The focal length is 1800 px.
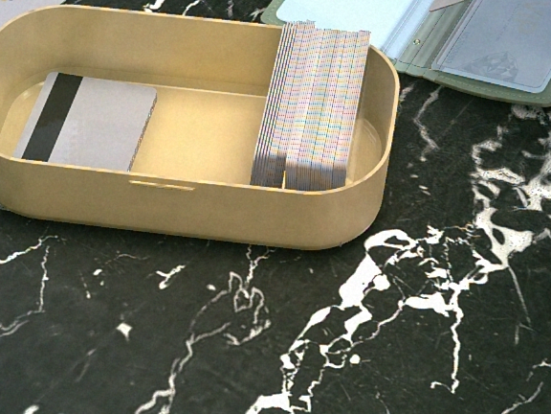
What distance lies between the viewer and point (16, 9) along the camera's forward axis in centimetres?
90.2

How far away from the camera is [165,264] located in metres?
0.793

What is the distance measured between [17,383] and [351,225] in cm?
15.9

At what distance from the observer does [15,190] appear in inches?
31.10

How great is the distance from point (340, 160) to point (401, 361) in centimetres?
8.8

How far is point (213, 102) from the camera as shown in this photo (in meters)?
0.857

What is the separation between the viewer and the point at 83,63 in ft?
2.827

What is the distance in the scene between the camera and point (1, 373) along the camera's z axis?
2.472 ft

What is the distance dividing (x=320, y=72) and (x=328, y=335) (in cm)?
11.7

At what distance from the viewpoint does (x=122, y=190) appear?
30.58 inches

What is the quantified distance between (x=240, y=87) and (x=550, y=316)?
18.9 centimetres

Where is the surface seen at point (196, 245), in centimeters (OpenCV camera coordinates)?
(-3.5, 1.7, 80.0)

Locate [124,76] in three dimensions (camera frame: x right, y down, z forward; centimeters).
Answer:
(-7.2, -6.3, 86.3)

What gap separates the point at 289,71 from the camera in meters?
0.793

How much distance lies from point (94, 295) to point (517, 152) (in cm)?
21.0

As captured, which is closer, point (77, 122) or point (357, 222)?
point (357, 222)

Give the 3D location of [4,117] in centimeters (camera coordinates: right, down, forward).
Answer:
(-12.7, -4.2, 84.6)

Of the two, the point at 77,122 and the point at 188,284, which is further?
the point at 77,122

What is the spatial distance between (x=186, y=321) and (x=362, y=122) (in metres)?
0.134

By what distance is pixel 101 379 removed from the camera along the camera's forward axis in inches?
29.59
